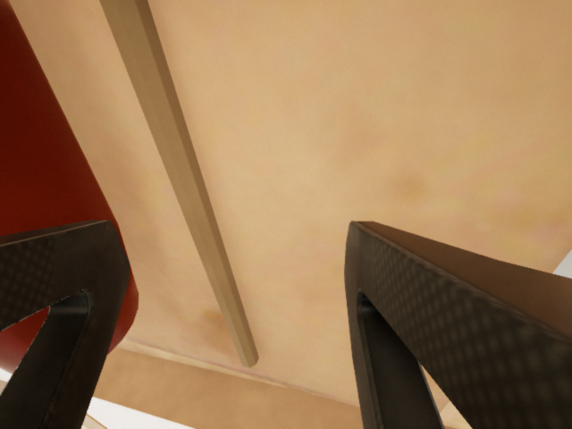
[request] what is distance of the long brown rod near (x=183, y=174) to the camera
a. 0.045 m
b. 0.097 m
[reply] b
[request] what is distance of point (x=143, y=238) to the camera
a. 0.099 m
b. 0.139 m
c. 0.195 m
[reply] b
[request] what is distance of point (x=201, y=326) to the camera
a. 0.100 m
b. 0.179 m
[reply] b
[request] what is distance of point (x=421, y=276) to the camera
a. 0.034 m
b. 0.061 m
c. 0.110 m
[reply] a
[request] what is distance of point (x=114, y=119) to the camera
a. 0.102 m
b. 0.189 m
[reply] a
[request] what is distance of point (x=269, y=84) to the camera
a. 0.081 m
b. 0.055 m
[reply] a
